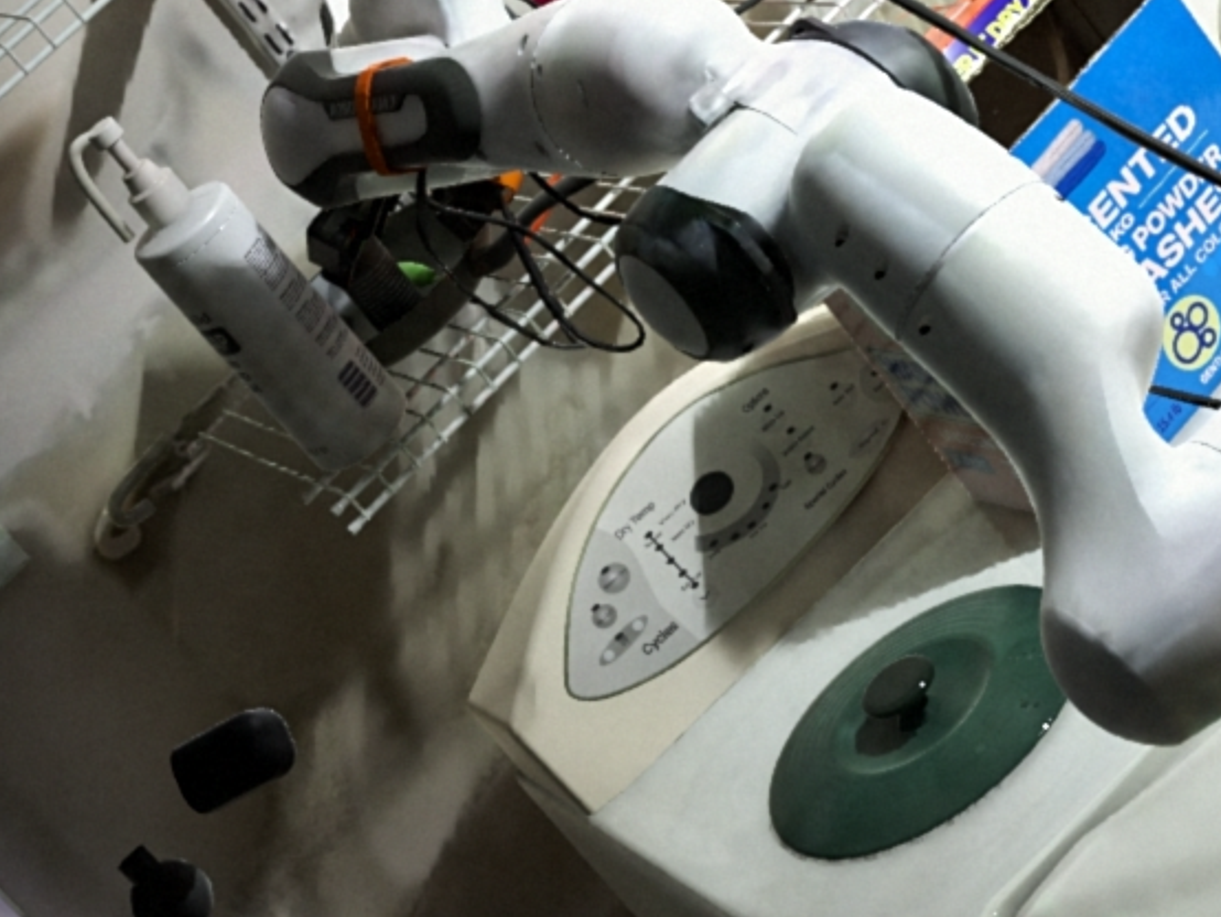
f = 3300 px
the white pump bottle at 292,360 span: 0.7 feet.
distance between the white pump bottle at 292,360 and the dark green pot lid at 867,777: 1.6 feet.
